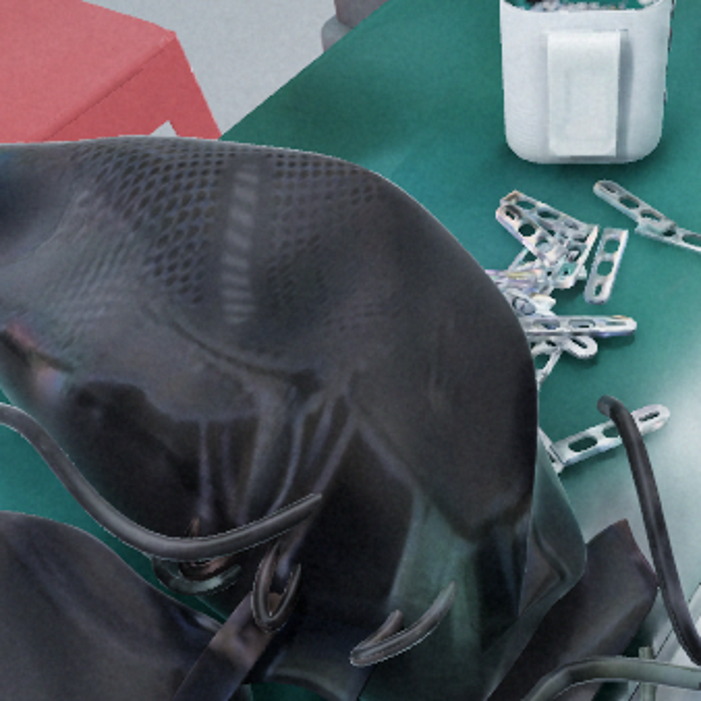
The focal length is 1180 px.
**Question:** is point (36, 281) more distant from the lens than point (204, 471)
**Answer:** yes

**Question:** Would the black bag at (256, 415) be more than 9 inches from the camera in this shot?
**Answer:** yes

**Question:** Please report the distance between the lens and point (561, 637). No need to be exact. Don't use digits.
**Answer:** thirteen inches

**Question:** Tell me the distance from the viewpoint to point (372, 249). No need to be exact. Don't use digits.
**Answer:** fifteen inches

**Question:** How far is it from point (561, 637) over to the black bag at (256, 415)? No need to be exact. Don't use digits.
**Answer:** four inches

